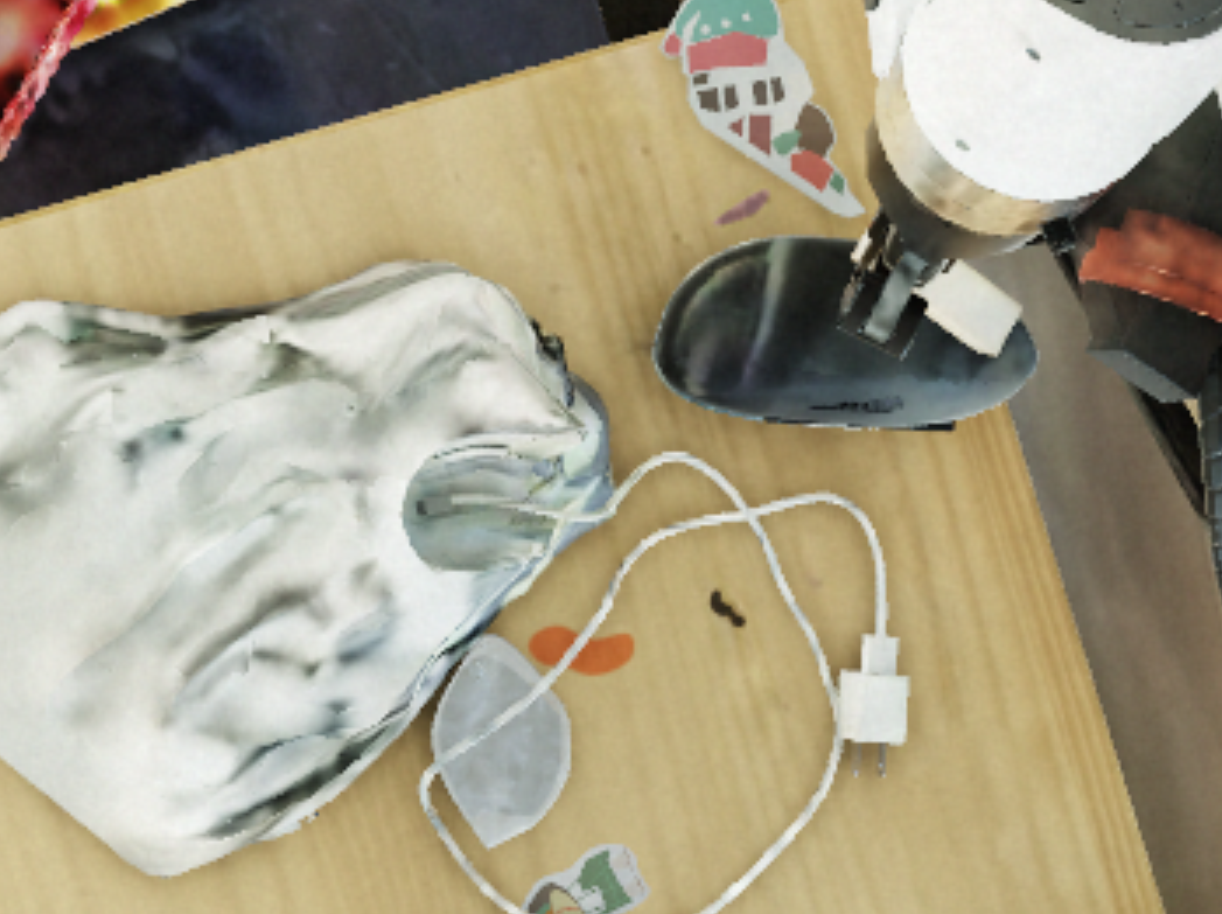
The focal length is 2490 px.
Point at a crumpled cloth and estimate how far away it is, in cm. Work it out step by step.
Location: (201, 478)
Edge pixels: (168, 315), (385, 749)
Span in pixels = sqrt((385 - 168)^2 + (749 - 315)^2) = 485 px
Actual span: about 20.1 cm
Distance from the camera = focal length * actual span / span in pixels = 2490 * 20.1 / 485 = 103.2 cm
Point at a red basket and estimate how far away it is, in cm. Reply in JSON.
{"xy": [1, 68], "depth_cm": 154.6}
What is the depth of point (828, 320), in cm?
107.3
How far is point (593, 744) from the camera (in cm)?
108.1
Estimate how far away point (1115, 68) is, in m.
0.68
